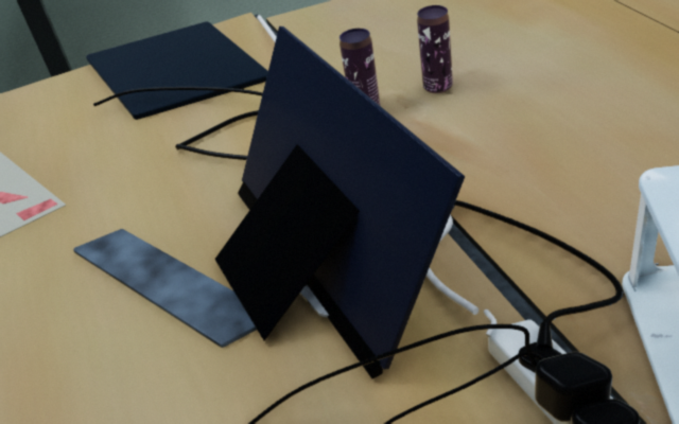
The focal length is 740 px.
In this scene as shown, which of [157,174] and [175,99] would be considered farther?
[175,99]

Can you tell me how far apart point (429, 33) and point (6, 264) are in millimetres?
695

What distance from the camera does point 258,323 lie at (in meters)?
0.850

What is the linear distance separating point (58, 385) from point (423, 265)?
448 mm

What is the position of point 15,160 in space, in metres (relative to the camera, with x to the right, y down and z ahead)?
(-0.539, -0.086, 1.231)

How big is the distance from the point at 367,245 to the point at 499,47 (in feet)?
2.072

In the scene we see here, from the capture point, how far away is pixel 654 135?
102.7 centimetres

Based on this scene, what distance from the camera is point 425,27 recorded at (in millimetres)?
1116

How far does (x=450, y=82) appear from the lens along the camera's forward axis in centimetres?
118.3

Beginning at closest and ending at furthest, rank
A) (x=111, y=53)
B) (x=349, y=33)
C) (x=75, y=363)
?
(x=75, y=363) < (x=349, y=33) < (x=111, y=53)

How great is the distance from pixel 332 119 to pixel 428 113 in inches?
13.43

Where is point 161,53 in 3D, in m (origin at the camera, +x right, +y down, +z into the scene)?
(-0.343, -0.306, 1.427)

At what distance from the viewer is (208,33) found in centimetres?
146.4

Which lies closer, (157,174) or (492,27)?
(157,174)

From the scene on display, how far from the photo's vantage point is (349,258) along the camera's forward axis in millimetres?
819

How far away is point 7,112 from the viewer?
1.363 m

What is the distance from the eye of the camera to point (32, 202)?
112.6 centimetres
